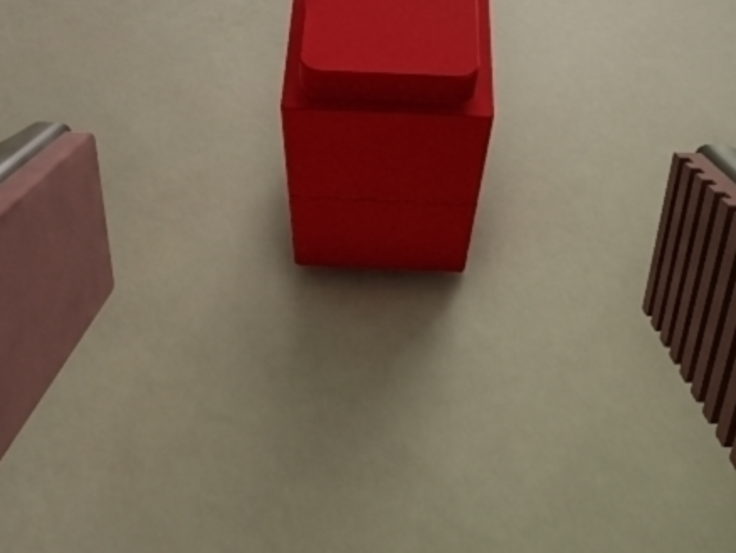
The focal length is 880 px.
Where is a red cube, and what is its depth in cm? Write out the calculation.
Location: (378, 37)
Endpoints: (280, 109), (493, 118)
Size in pixels = sqrt((493 - 280)^2 + (118 - 109)^2) = 213 px
Real size ≈ 3.2 cm
Depth = focal length * real size / size in pixels = 880 * 3.2 / 213 = 13.2 cm
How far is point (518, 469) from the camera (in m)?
0.148
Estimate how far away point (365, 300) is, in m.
0.163
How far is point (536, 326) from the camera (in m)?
0.161
